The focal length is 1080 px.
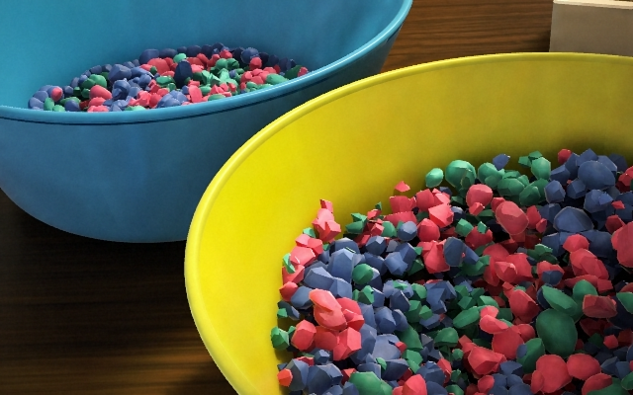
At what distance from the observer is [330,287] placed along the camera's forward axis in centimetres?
27.2

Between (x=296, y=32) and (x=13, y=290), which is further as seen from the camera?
(x=296, y=32)

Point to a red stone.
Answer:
[485, 196]

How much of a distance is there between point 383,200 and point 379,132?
0.019 metres

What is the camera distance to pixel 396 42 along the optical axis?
0.477 meters

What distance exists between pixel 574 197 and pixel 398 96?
56 mm

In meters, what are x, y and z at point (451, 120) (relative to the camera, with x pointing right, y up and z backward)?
(0.039, 0.022, -0.310)

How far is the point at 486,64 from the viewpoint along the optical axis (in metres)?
0.309

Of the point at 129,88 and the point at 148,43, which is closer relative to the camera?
the point at 129,88

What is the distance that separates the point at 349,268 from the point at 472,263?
3.4 centimetres

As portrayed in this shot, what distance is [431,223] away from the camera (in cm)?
29.4

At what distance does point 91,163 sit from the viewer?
1.011 ft

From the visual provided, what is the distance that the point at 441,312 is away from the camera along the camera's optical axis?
0.917 ft

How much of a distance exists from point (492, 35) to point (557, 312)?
233mm

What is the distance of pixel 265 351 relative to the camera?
0.253m

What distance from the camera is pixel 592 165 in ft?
0.960

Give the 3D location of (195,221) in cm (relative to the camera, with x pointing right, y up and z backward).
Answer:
(-2.7, -0.5, -24.4)

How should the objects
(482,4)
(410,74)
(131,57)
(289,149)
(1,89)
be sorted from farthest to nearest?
(482,4) → (131,57) → (1,89) → (410,74) → (289,149)
